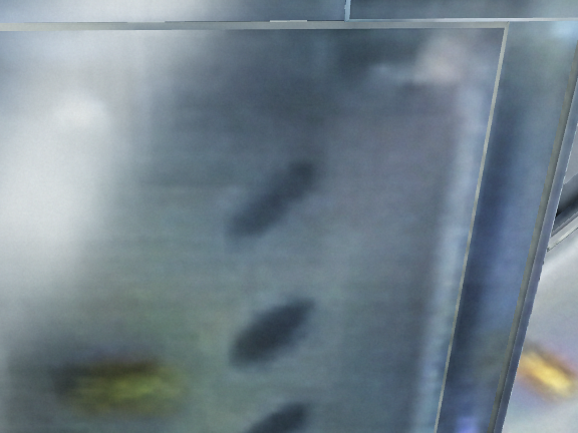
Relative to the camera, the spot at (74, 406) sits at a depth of 88 mm.
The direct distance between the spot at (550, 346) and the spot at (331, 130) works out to 97 mm.
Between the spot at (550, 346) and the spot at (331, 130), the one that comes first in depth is the spot at (331, 130).
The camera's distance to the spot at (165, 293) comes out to 80 mm.
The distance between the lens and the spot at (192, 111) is 69 mm.
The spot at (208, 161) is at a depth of 71 mm.
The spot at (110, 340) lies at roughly 83 mm from the camera.
